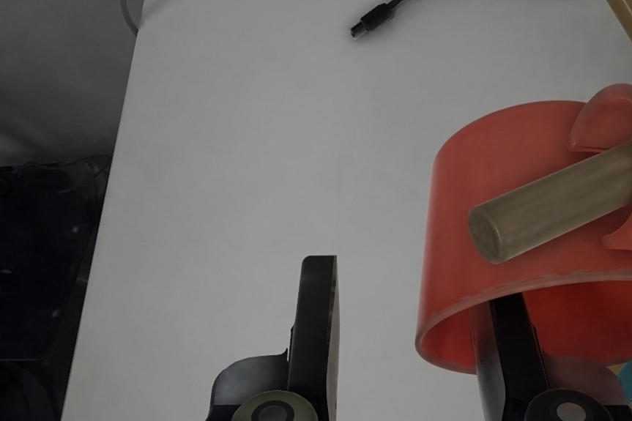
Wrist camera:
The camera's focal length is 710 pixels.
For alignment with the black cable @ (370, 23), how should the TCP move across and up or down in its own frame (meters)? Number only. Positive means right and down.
[-0.010, 0.064]
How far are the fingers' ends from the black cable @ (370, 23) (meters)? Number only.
0.410
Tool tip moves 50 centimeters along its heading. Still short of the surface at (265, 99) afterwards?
No.
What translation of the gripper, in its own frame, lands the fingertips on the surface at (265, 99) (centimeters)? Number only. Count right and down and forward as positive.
[-9.0, 11.6, 38.5]
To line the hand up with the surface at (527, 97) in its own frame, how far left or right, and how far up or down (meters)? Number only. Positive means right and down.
[0.097, 0.096]
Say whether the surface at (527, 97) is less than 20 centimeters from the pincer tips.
No.
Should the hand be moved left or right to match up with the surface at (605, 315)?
right
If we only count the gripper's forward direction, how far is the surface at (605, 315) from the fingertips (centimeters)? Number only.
1.1
